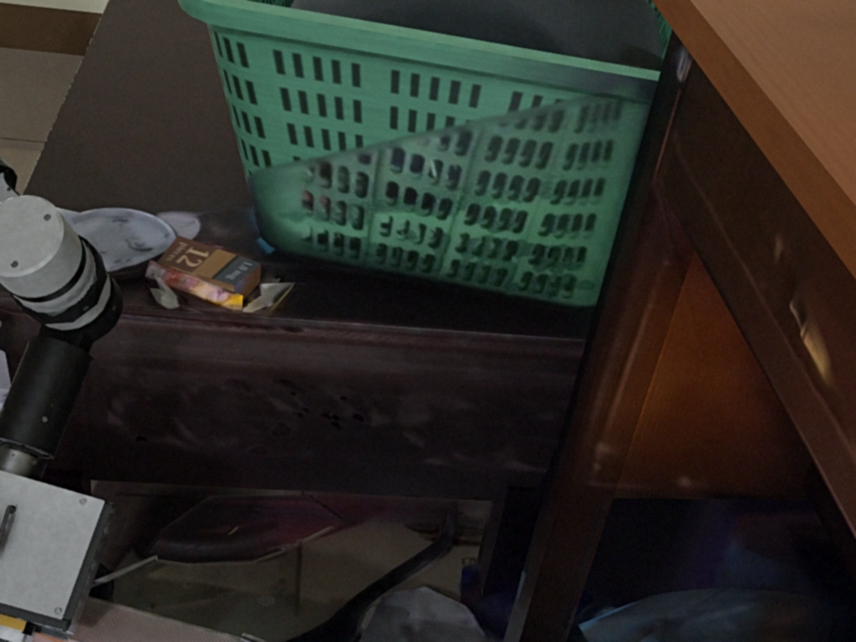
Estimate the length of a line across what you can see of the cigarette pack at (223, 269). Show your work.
Real span ≈ 8.6 cm
Edges: (170, 245), (257, 284)
Span in pixels = √((257 - 170)² + (284 - 245)²) = 95 px
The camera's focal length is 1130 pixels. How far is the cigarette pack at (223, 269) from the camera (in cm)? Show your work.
Depth = focal length × real span / span in pixels = 1130 × 8.6 / 95 = 102.3 cm
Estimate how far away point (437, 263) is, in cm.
101.9
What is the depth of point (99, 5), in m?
2.225
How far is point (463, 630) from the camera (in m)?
1.234
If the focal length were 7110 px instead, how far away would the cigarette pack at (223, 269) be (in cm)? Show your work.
Depth = focal length × real span / span in pixels = 7110 × 8.6 / 95 = 643.6 cm
